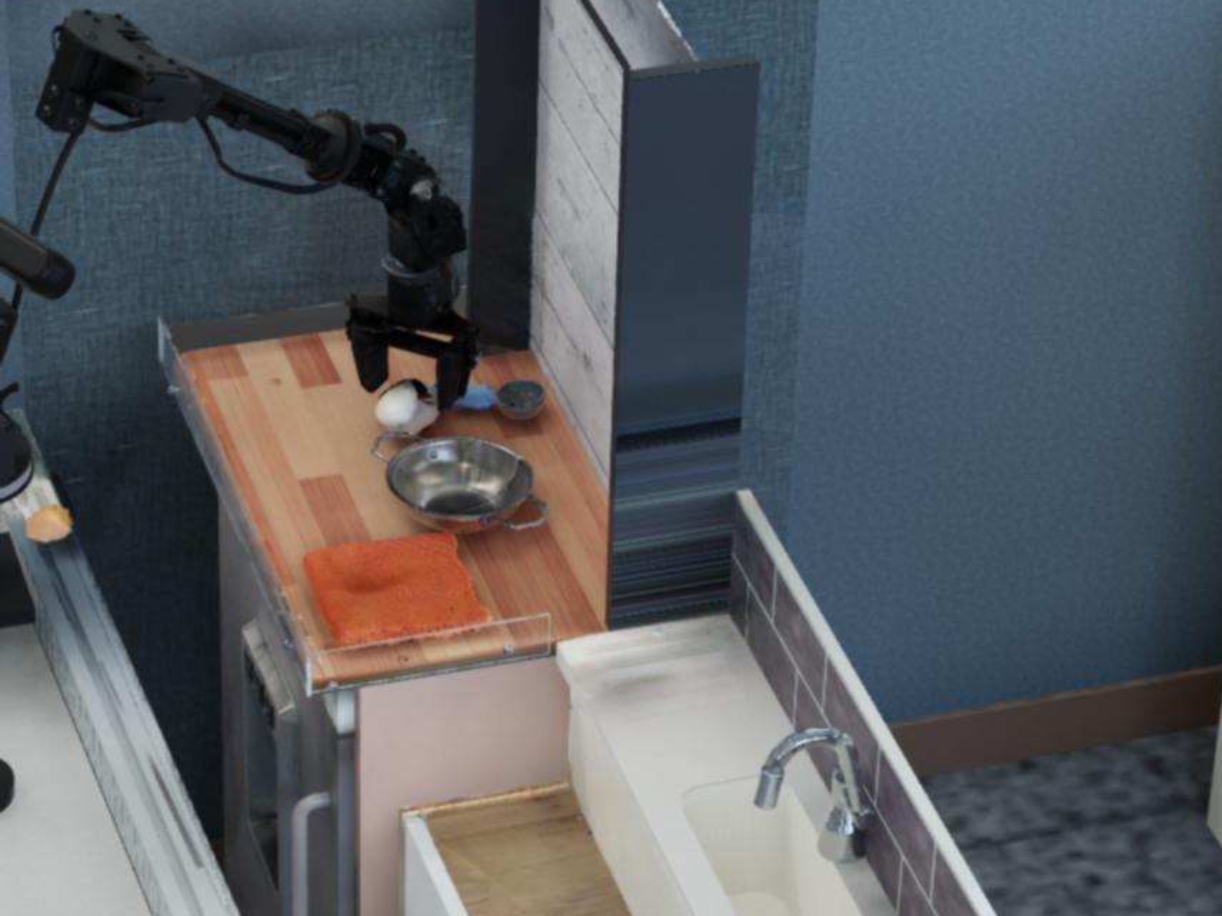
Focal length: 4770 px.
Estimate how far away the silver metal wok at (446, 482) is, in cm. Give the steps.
Physical size ≈ 10.0 cm
Endpoints: (386, 477), (531, 490)
Size in pixels = √((531 − 386)² + (490 − 477)²) = 146 px
Distance = focal length × physical size / size in pixels = 4770 × 10.0 / 146 = 326.7 cm
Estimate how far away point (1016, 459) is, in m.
3.815
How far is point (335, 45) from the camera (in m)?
3.398
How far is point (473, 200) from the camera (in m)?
3.350
